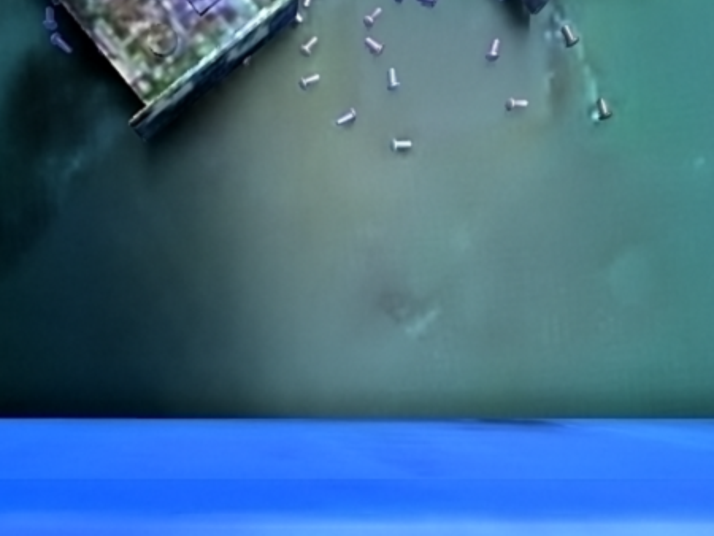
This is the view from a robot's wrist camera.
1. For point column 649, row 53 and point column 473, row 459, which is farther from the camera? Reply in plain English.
When point column 649, row 53 and point column 473, row 459 are compared by camera distance, the farther is point column 649, row 53.
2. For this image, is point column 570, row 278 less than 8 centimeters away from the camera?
no
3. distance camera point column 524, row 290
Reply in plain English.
From where the picture was taken, point column 524, row 290 is about 12.0 centimeters away.
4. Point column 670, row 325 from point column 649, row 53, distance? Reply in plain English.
Going straight from point column 670, row 325 to point column 649, row 53 covers 6.3 centimeters.
